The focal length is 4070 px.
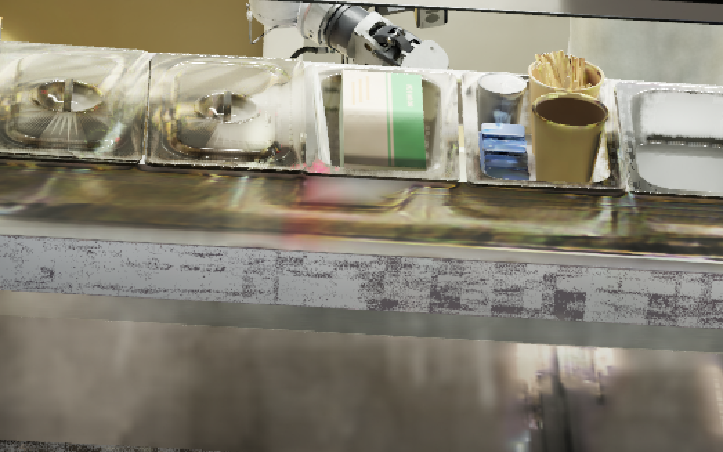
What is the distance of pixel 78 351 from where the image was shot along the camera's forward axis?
4.390m

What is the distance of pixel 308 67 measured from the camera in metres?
4.490

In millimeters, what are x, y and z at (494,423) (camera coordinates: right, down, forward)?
(141, 210, 4316)

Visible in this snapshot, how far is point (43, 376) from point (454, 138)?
50.6 centimetres

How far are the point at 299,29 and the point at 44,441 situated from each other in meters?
0.759

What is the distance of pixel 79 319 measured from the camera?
14.603ft

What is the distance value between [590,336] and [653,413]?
17.1 centimetres

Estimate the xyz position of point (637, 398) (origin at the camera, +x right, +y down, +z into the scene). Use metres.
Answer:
(0.298, 0.186, 4.383)

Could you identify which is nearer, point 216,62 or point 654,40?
point 216,62

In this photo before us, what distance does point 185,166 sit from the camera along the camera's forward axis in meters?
4.258

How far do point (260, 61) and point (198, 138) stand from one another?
0.694 ft

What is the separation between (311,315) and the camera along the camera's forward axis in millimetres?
4495

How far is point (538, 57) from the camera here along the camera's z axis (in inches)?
174.98

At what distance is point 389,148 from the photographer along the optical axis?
4316 millimetres

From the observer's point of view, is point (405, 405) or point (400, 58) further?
point (400, 58)

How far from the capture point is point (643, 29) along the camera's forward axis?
4909 millimetres
